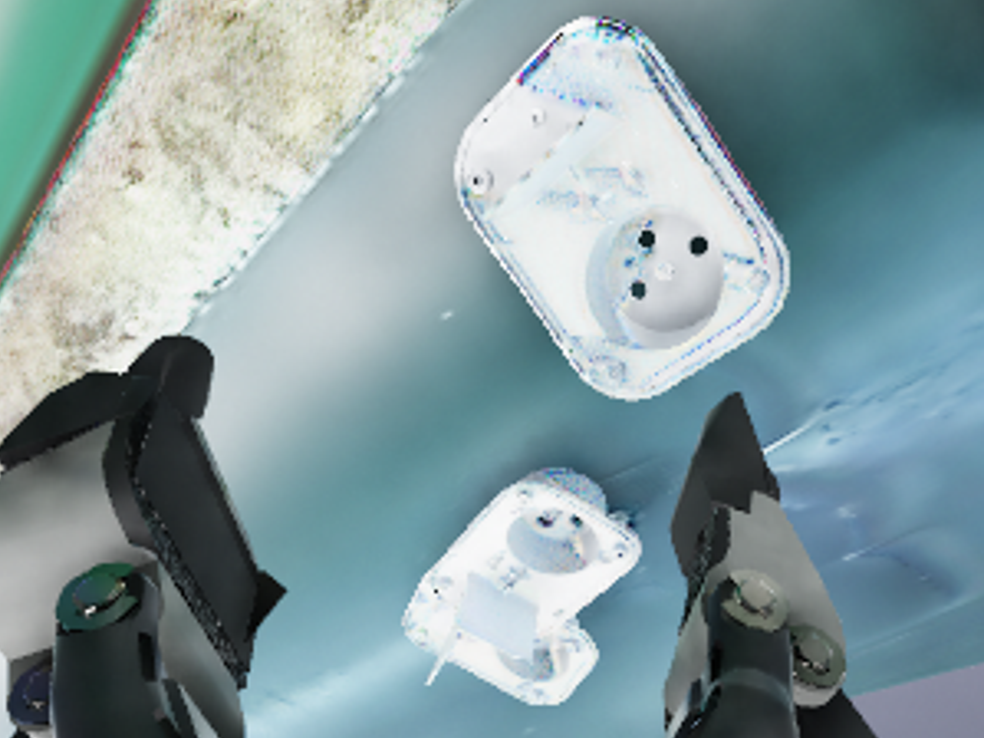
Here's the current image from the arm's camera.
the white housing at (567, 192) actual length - 8.1 cm
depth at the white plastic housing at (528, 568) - 24.0 cm
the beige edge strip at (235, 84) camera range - 15.4 cm
